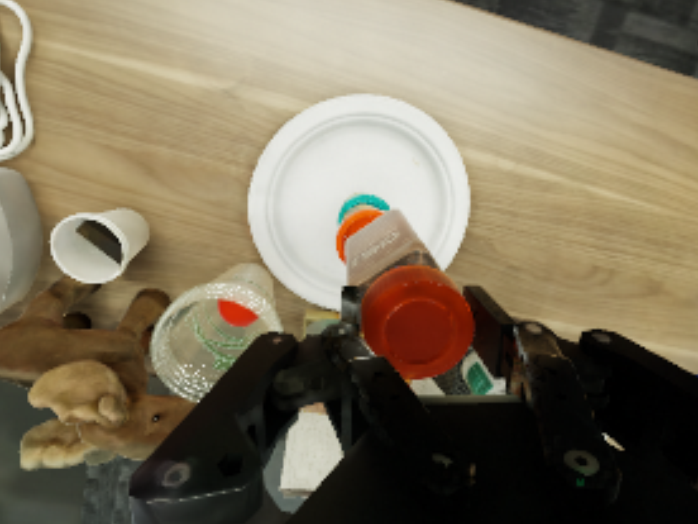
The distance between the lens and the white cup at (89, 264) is 35.0 centimetres.
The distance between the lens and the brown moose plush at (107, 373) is 27.9 centimetres.
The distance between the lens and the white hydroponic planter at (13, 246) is 34.1 centimetres.
